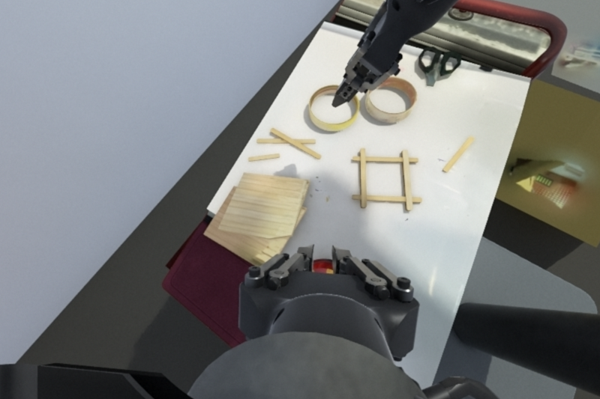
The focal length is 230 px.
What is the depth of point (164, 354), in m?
0.96
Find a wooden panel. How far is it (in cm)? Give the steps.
Pixel: (255, 198)
Edges: (231, 198), (300, 211)
Apparent size = √((300 - 231)² + (211 - 198)²) = 70 px
True size ≈ 11.7 cm
Distance = focal length × true size / apparent size = 230 × 11.7 / 70 = 38.4 cm
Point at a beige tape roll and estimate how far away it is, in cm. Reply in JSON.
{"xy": [394, 81], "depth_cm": 44.8}
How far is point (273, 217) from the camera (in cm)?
37.0
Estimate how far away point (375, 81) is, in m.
0.23
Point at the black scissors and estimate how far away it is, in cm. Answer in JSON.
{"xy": [430, 70], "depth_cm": 45.7}
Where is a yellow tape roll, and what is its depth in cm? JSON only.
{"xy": [328, 87], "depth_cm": 45.3}
